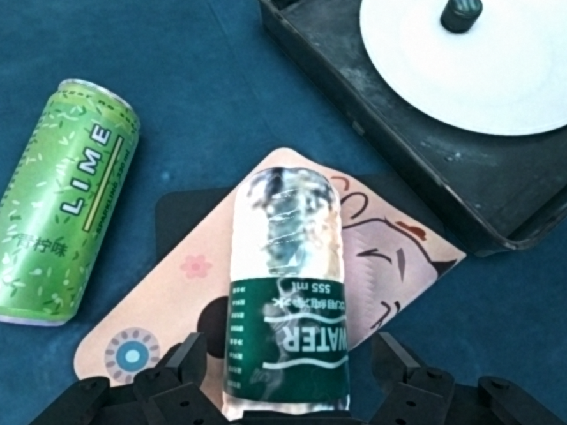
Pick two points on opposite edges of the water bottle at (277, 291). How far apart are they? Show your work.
Actual size ≈ 6.0 cm
Edge pixels: (228, 294), (345, 289)
Size in pixels = √((345 - 228)² + (294 - 289)²) = 117 px
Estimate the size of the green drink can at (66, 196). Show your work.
Actual size ≈ 14.5 cm
Edge pixels: (7, 322), (114, 94)
Size in pixels = √((114 - 7)² + (322 - 94)²) = 252 px
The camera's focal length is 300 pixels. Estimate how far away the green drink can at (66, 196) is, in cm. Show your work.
Distance from the camera = focal length × actual size / size in pixels = 300 × 14.5 / 252 = 17.3 cm
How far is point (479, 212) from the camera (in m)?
0.221
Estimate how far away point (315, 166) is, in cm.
22.3
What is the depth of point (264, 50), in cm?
26.2
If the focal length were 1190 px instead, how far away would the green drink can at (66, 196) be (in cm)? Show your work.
Distance from the camera = focal length × actual size / size in pixels = 1190 × 14.5 / 252 = 68.5 cm
